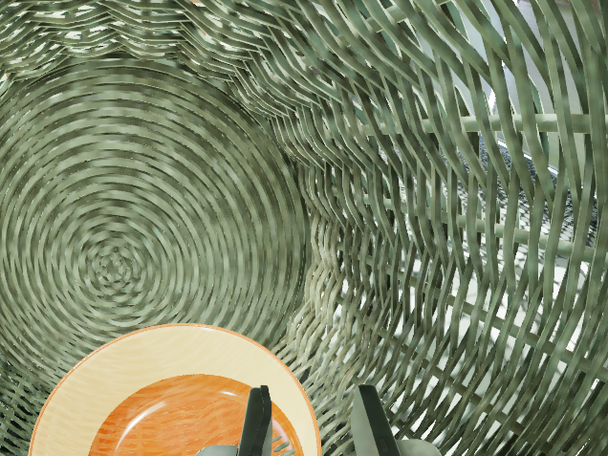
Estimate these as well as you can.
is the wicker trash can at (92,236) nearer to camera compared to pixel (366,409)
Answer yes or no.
No
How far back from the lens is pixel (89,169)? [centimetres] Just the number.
10.8
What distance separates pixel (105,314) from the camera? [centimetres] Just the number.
12.5
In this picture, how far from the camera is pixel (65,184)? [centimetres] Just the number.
10.5
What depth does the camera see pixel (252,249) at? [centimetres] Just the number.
14.4
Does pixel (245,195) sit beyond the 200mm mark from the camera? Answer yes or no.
No
